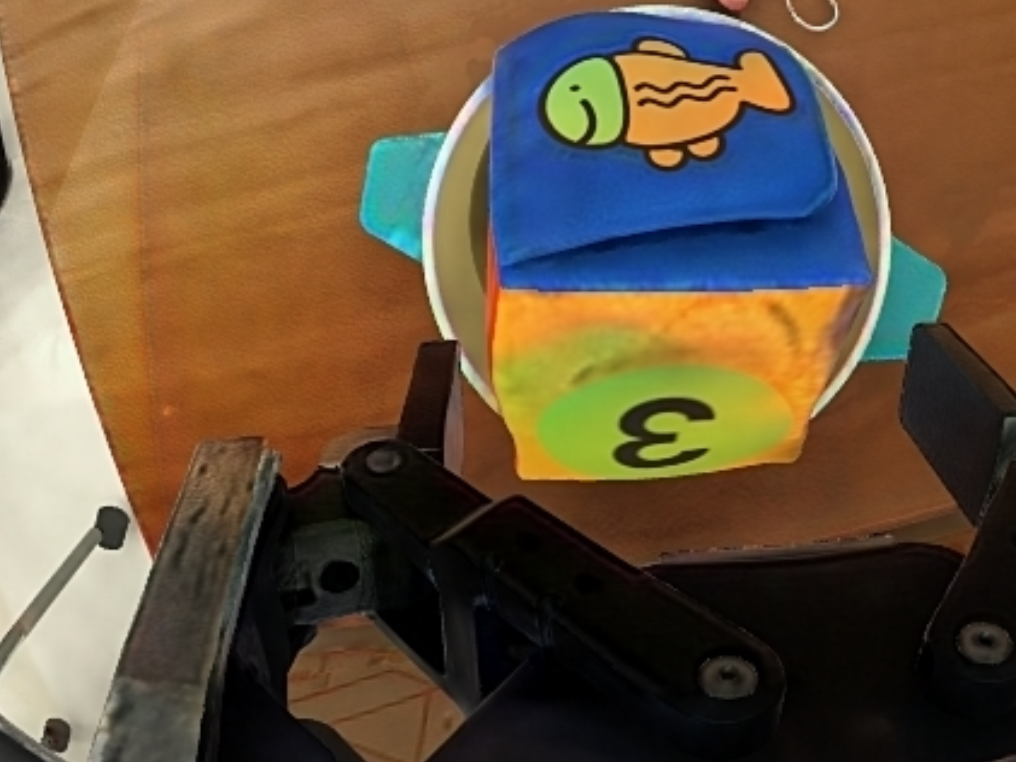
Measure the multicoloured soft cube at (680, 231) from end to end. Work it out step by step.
True span ≈ 11.0 cm
Endpoints: (680, 19), (680, 474)
Span in pixels = 474 - 19 = 455 px
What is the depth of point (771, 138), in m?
0.17
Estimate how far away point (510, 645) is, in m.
0.10
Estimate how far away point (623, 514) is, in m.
0.30
